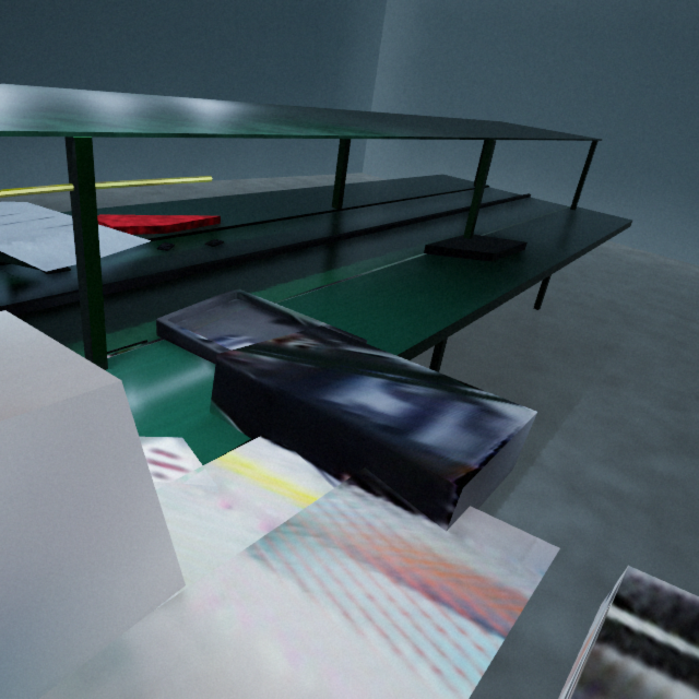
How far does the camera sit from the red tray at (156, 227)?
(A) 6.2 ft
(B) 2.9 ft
A
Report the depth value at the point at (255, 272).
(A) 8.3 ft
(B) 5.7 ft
B
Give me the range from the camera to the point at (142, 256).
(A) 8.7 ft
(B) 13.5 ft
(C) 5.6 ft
C
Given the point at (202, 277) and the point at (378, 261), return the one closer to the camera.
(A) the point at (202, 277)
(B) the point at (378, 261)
A
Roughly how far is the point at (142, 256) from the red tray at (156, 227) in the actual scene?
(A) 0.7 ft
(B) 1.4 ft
A
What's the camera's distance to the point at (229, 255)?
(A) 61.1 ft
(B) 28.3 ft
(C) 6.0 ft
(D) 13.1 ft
C
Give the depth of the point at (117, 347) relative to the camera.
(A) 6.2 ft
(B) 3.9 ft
B
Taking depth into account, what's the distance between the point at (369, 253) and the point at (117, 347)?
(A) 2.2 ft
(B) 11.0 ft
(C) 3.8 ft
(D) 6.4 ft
C
